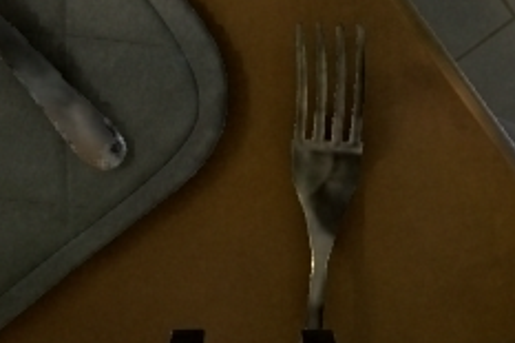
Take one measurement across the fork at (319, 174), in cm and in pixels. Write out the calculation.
Actual span ≈ 2.1 cm
Opposite edges: (292, 174), (359, 176)
Span in pixels = sqrt((359 - 292)^2 + (176 - 174)^2) = 67 px
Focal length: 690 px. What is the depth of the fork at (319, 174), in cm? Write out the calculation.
Distance = focal length * actual span / span in pixels = 690 * 2.1 / 67 = 21.6 cm
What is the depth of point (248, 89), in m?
0.21
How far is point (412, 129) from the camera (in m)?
0.22
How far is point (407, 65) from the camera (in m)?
0.21
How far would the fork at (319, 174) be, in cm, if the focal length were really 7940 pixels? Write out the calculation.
Distance = focal length * actual span / span in pixels = 7940 * 2.1 / 67 = 248.9 cm
